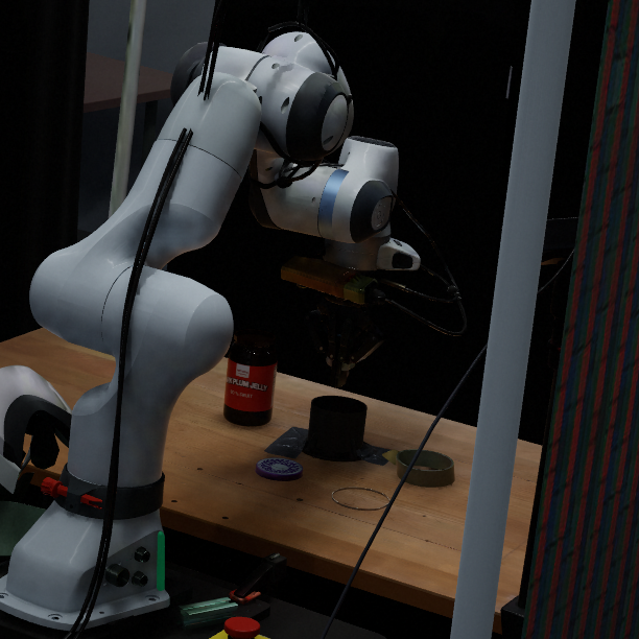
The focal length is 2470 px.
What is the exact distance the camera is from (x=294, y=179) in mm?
3175

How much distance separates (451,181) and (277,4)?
390mm

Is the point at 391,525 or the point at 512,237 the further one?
the point at 391,525

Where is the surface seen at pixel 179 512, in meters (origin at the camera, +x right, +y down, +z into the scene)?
(-0.184, 0.252, 3.224)

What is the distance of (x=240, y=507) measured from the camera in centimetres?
325.8

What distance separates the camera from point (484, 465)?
1.759m

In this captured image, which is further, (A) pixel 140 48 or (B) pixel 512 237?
(A) pixel 140 48

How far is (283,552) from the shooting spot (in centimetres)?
315.5

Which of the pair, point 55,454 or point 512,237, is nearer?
point 512,237

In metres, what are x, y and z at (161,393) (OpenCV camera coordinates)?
(-0.178, 0.083, 2.771)

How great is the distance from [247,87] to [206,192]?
14.2 centimetres

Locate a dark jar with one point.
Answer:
(242, 395)

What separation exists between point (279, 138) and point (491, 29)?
929 mm

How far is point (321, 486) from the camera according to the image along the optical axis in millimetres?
3365

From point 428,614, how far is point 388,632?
3.76 inches

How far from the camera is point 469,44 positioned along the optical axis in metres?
3.784

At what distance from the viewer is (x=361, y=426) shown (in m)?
3.482

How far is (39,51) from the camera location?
3817mm
